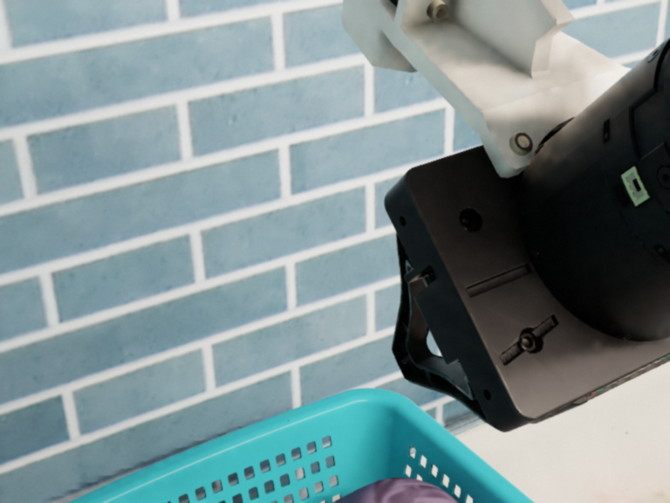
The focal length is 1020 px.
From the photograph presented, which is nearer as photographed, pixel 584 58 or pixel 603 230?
pixel 603 230

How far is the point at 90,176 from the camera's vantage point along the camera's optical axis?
0.56 m

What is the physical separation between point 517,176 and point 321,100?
380mm

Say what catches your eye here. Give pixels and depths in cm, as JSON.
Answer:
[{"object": "turquoise plastic basket", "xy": [368, 414], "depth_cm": 62.7}]

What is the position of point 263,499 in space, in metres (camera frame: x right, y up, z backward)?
(-0.042, -0.147, -0.606)

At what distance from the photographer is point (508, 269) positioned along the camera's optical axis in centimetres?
23.8

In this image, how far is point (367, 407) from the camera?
626 mm

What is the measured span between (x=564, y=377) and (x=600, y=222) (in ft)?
0.13

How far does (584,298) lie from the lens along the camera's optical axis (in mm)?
233

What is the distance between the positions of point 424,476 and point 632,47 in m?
0.35

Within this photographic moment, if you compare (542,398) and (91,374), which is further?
(91,374)

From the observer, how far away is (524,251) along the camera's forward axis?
0.792 ft

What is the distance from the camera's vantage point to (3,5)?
50.1 cm

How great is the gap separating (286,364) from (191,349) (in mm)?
76

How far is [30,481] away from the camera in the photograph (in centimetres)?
62.1

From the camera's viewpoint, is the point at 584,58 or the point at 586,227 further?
the point at 584,58

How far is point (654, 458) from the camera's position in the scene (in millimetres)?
730

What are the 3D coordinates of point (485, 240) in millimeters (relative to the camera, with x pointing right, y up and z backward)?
(35, 3, -239)
